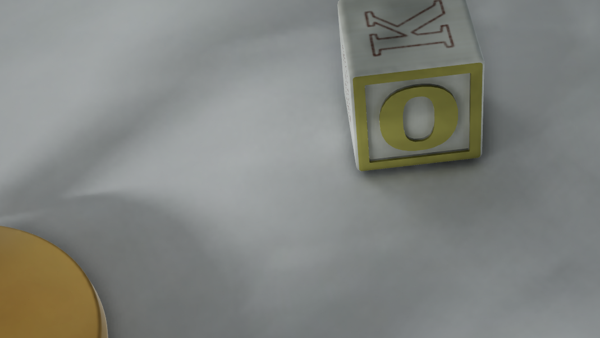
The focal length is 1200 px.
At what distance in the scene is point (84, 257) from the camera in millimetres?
276

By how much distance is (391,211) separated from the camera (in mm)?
278

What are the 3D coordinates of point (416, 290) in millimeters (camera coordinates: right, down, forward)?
(25, 26, 260)

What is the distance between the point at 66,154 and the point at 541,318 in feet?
0.412

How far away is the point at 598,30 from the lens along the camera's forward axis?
1.049 feet

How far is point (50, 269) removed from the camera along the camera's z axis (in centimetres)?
24.6

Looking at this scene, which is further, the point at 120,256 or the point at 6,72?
the point at 6,72

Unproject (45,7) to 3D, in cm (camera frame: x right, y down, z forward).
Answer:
(-7.5, -4.7, 35.0)

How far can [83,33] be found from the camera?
33.9 cm

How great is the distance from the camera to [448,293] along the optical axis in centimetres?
25.9

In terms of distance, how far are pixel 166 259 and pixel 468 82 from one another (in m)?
0.079

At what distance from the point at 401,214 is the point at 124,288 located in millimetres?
65

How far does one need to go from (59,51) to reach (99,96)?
0.025m

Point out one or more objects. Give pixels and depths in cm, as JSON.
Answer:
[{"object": "alphabet block", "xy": [411, 59], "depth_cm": 26.9}]

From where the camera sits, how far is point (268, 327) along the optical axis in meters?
0.256

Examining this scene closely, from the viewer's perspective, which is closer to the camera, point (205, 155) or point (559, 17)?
point (205, 155)

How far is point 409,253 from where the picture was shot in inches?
10.56
